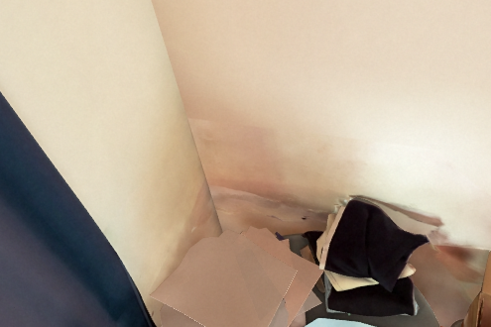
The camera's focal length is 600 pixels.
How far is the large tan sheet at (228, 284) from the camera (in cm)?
181.7
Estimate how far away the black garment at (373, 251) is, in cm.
164.8
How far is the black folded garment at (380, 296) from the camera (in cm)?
155.2
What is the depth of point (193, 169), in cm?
186.9
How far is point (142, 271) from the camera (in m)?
1.650
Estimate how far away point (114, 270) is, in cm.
136.1
